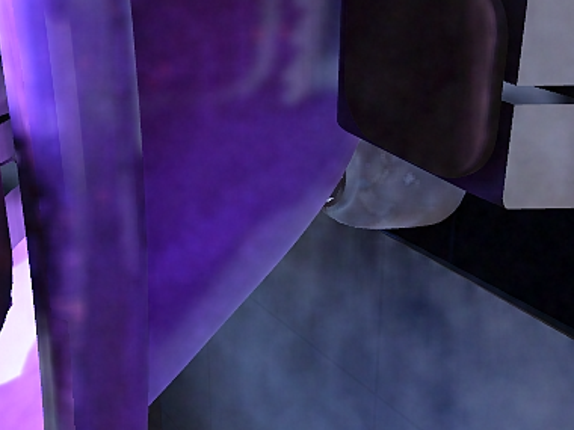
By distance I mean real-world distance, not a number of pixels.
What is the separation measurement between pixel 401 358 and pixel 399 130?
5.659ft

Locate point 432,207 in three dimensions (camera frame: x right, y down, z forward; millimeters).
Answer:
(75, -4, 415)

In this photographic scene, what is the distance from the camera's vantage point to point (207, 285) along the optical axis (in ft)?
0.463

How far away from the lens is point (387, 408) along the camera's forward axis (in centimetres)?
188.7

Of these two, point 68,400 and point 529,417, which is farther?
point 529,417

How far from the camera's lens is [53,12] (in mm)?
61

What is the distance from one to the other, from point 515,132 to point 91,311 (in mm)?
60

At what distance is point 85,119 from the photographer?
2.59 inches

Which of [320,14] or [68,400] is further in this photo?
[320,14]

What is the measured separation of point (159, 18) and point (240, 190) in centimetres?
4.1

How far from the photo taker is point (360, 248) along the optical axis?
1.822 metres

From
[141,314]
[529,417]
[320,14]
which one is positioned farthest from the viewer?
[529,417]

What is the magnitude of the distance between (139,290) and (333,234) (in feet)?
5.986

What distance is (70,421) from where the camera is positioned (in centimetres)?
8.2

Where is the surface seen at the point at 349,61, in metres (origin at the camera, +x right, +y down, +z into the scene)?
(0.010, -0.025, 0.127)

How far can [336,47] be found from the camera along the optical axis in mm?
145

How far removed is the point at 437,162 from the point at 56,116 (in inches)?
2.55

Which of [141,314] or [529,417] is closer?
[141,314]

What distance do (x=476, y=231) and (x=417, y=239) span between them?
4.7 cm

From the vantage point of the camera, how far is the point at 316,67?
140mm

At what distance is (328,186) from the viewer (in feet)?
0.598

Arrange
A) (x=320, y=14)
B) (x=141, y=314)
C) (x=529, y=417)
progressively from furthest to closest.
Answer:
(x=529, y=417), (x=320, y=14), (x=141, y=314)

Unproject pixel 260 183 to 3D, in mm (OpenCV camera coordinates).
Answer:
(-5, -6, 139)
